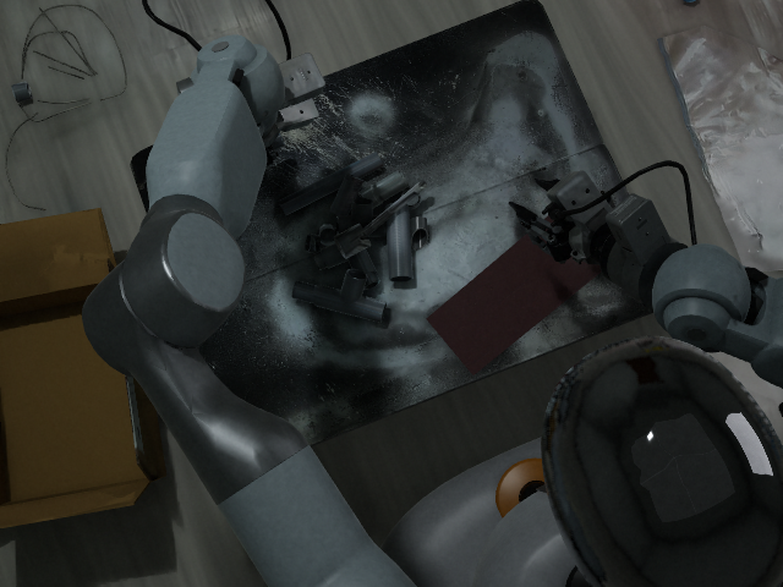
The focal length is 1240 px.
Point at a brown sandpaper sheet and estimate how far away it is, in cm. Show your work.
Position in the image: (527, 268)
Edges: (489, 264), (538, 323)
Apparent span = √((538 - 489)² + (323 - 264)²) = 77 px
Physical span ≈ 9.8 cm
Depth = focal length · physical span / apparent span = 1240 · 9.8 / 77 = 157.8 cm
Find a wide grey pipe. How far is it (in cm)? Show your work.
Position in the image: (397, 225)
Edges: (397, 211), (401, 282)
Apparent span = √((401 - 397)² + (282 - 211)²) = 71 px
Physical span ≈ 9.0 cm
Depth = focal length · physical span / apparent span = 1240 · 9.0 / 71 = 157.2 cm
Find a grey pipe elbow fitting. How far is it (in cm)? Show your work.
Position in the image: (333, 258)
Edges: (320, 250), (375, 273)
Apparent span = √((375 - 320)² + (273 - 250)²) = 60 px
Physical span ≈ 7.6 cm
Depth = focal length · physical span / apparent span = 1240 · 7.6 / 60 = 157.1 cm
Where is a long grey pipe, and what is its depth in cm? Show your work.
Position in the image: (304, 199)
Edges: (281, 208), (380, 158)
Apparent span = √((380 - 281)² + (208 - 158)²) = 111 px
Physical span ≈ 14.4 cm
Depth = focal length · physical span / apparent span = 1240 · 14.4 / 111 = 160.9 cm
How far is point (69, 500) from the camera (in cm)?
168.1
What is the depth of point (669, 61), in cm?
192.0
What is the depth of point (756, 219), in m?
1.85
